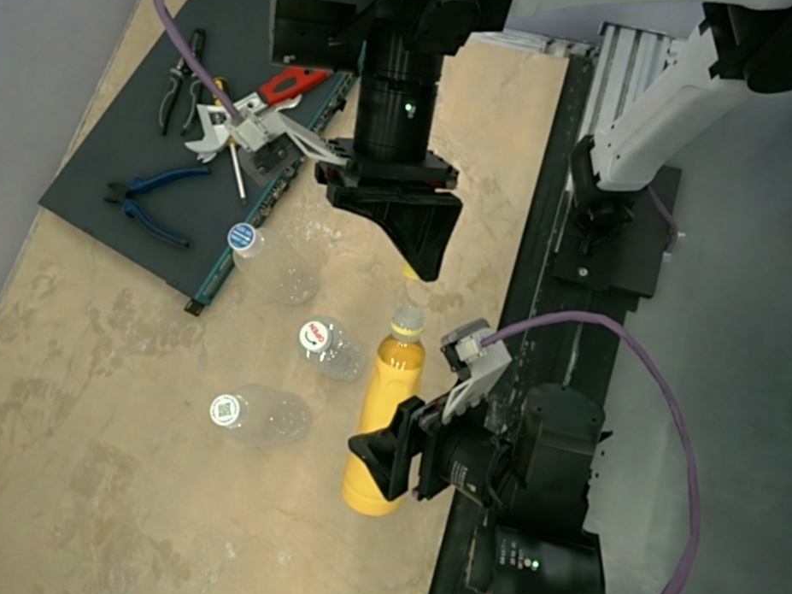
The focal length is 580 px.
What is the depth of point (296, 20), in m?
0.363
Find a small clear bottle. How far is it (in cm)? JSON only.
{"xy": [349, 367], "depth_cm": 68.9}
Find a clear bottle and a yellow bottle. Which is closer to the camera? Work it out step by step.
Clear bottle: pixel (284, 278), depth ~ 66.8 cm
Yellow bottle: pixel (400, 370), depth ~ 51.4 cm
Compare the depths: 51.4 < 66.8
Answer: yellow bottle
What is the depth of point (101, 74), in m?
0.948
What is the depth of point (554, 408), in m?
0.417
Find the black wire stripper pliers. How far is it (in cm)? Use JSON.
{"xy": [174, 81], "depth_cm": 84.2}
